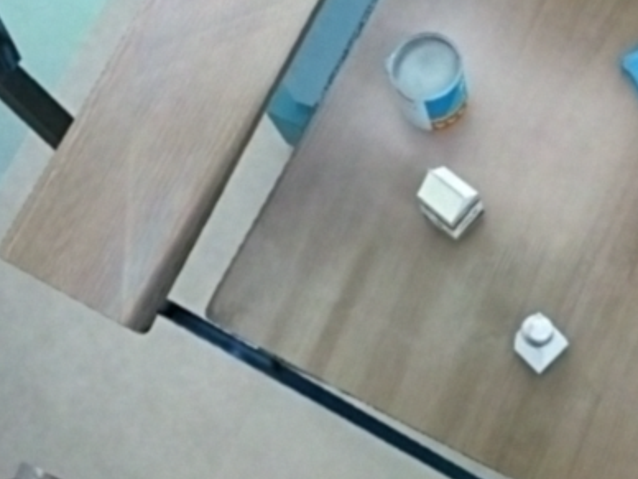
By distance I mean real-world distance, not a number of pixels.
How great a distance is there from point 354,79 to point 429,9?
0.10 metres

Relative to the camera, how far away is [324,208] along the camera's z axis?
113.7cm

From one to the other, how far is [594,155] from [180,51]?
0.40 m

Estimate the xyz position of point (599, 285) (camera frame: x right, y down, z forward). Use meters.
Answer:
(0.250, 0.041, 1.066)

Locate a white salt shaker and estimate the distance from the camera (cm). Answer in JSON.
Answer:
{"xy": [536, 330], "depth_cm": 99.2}

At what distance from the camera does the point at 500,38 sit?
114.6 cm

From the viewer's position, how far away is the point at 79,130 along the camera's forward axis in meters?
1.10

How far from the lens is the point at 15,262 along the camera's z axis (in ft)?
3.54

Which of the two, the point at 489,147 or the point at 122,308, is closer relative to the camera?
the point at 122,308

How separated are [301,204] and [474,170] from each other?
6.62 inches

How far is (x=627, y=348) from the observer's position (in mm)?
1047

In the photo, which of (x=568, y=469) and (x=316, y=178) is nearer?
(x=568, y=469)

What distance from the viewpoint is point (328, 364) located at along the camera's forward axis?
3.596 ft

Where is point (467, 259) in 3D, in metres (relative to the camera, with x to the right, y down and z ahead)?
(0.137, 0.018, 1.096)

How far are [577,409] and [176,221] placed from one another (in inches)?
15.39

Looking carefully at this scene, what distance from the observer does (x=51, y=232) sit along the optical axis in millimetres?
1078

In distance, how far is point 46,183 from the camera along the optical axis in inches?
43.02
